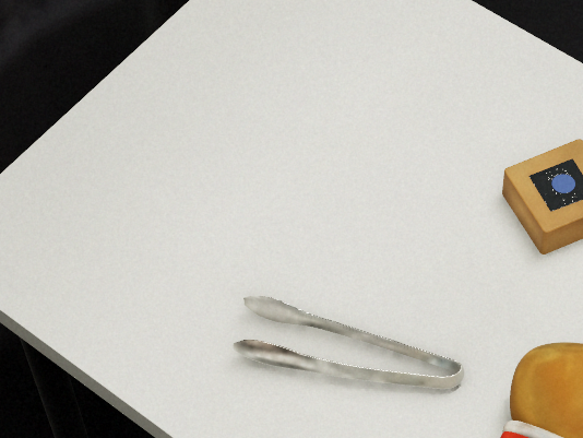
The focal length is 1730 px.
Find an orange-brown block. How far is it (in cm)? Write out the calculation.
Pixel: (566, 210)
Opposite edges: (544, 153), (580, 240)
Apparent span = sqrt((580 - 544)^2 + (240 - 153)^2) = 94 px
Real span: about 9.5 cm
Distance from the camera = focal length * real span / apparent span = 1730 * 9.5 / 94 = 174.8 cm
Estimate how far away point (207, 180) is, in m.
1.806
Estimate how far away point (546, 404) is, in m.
1.554
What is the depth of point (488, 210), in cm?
175.9
